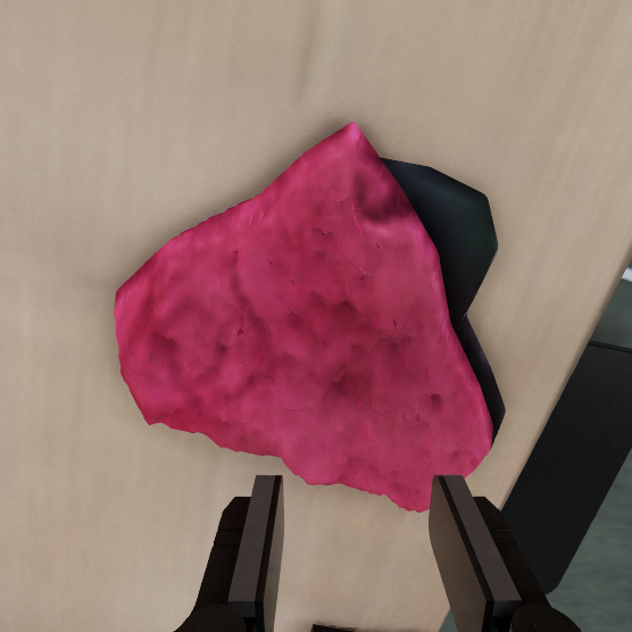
Is the surface at (31,248) farther from the camera than the surface at (329,148)? True or false?

True

Is the surface at (422,607) farther from the camera than the crinkled pink slab located at (257,314)? True or false?

True

Is the surface at (389,265) farther from the camera than the surface at (399,452)? True or false?

False

What's the camera depth reading for the surface at (193,26)? A rough figure will do.

7 in

How far is the surface at (571,109) from me, looking through this camera? A rough figure will do.

7 in

how far the surface at (329,148) from the crinkled pink slab located at (257,314)
A rough figure will do.

3 in

